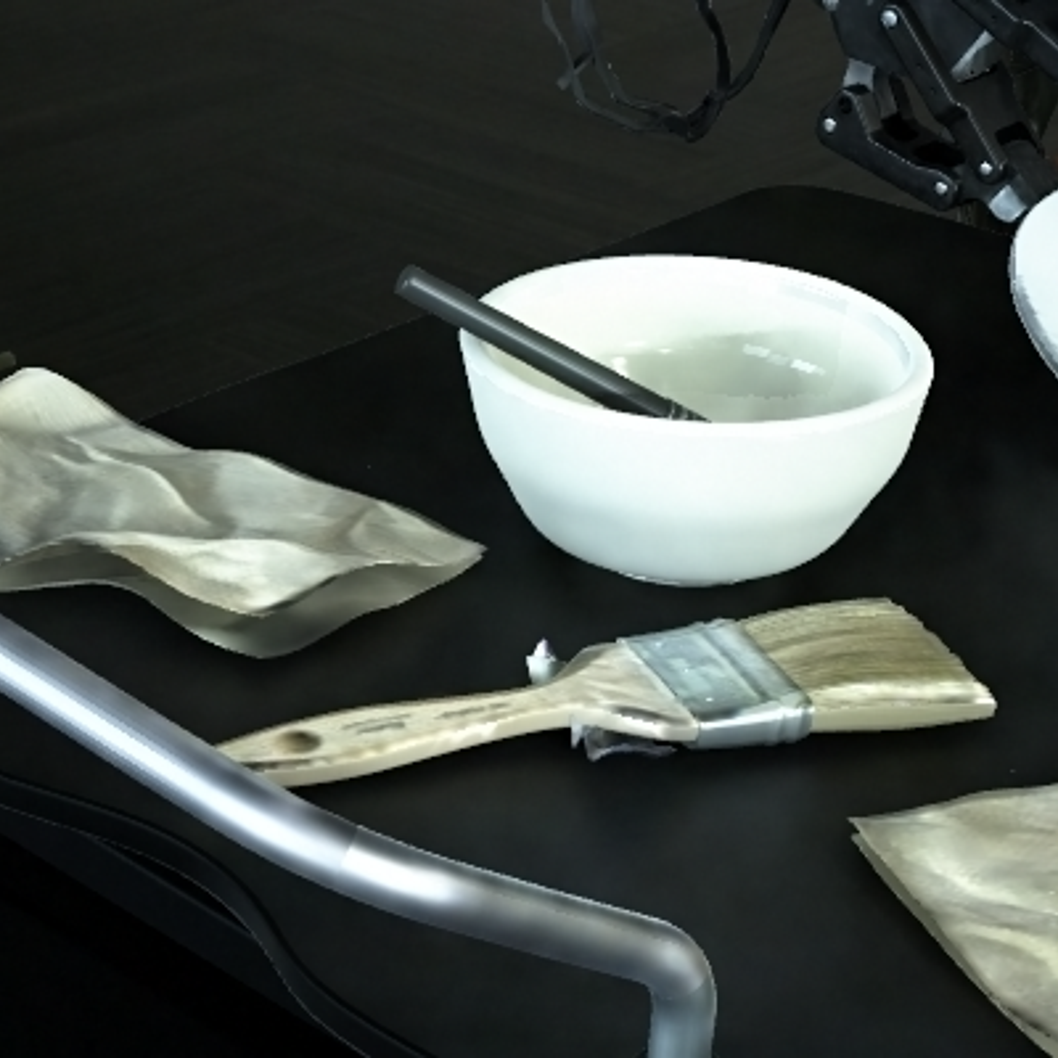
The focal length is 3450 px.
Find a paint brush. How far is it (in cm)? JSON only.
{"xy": [749, 659], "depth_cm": 90.5}
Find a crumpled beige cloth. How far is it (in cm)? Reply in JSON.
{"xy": [212, 538], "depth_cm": 96.9}
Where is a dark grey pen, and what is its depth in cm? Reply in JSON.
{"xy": [490, 326], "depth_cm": 95.4}
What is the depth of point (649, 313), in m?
1.03
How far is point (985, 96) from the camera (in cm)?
111.9
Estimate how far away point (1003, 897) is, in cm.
82.3
